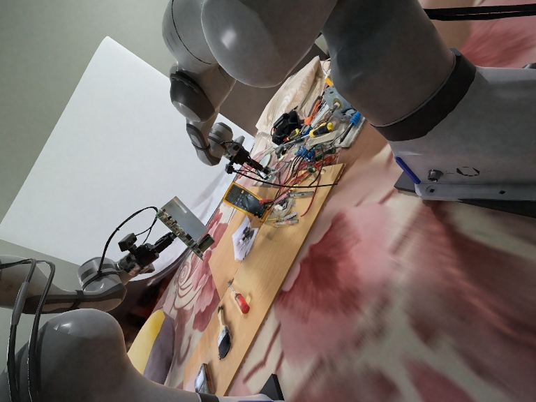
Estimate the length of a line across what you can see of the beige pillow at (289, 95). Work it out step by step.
Real span ≈ 51.9 cm
Endpoints: (259, 130), (320, 61)
Span in the image = √((320 − 259)² + (130 − 61)²) = 92 px
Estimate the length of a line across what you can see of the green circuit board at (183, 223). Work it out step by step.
Real span ≈ 24.7 cm
Endpoints: (164, 204), (208, 247)
Span in the image = √((208 − 164)² + (247 − 204)²) = 62 px
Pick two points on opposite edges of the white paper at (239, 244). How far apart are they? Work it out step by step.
Real span ≈ 16.8 cm
Endpoints: (234, 257), (249, 221)
Span in the image = √((249 − 234)² + (257 − 221)²) = 39 px
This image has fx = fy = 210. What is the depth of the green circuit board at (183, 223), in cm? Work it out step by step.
Distance = focal length × real span ÷ span in the image = 210 × 24.7 ÷ 62 = 83.7 cm
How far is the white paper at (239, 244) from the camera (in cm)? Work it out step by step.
Distance = focal length × real span ÷ span in the image = 210 × 16.8 ÷ 39 = 90.5 cm
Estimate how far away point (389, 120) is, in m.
0.274
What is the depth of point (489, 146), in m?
0.228
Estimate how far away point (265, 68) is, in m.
0.196
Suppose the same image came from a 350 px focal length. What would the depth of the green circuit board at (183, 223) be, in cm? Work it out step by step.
Distance = focal length × real span ÷ span in the image = 350 × 24.7 ÷ 62 = 139.4 cm
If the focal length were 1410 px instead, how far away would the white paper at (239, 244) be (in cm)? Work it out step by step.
Distance = focal length × real span ÷ span in the image = 1410 × 16.8 ÷ 39 = 607.4 cm
